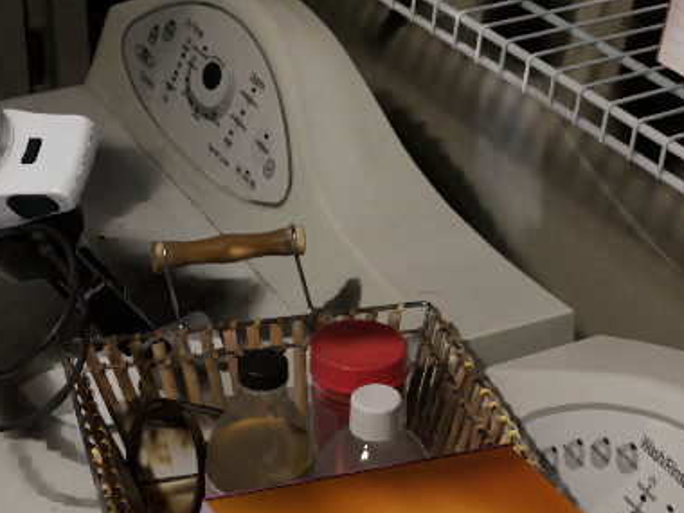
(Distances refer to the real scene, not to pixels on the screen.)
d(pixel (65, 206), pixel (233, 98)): 16.2 inches
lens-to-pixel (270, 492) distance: 24.5 inches
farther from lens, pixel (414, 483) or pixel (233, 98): pixel (233, 98)
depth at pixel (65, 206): 39.6 inches
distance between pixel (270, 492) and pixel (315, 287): 25.4 inches
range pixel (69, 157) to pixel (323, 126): 13.8 inches
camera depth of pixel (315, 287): 49.7 inches
